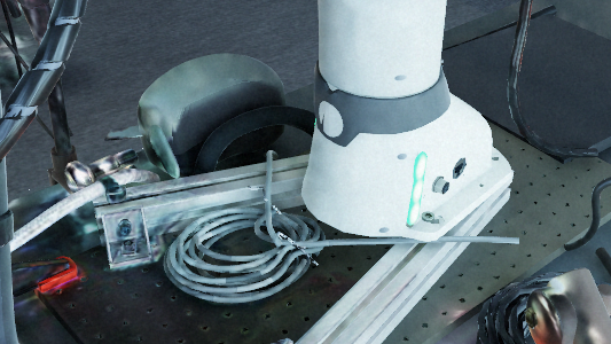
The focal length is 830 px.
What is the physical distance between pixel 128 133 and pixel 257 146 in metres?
0.151

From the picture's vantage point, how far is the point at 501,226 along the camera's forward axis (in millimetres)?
867

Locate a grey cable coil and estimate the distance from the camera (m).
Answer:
(221, 225), 0.863 m

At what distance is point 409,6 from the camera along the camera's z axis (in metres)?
0.677

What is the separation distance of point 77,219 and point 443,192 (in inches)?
15.33

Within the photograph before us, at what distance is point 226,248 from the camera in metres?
0.841

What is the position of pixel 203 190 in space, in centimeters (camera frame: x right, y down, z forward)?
(-10.3, 1.9, 85.8)

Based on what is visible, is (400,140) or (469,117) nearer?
(400,140)

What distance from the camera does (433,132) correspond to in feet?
2.487

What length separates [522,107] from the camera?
1064mm

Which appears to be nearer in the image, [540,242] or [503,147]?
[540,242]

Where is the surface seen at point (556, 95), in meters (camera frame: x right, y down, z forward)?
(0.334, -0.102, 1.090)

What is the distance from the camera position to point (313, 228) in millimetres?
860

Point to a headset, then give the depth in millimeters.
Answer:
(212, 118), 929 millimeters

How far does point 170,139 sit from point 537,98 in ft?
1.603

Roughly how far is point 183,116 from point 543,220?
399 mm

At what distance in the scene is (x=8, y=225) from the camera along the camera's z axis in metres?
0.381

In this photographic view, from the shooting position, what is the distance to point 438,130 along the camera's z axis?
76.2cm

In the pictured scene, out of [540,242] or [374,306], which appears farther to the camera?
[540,242]
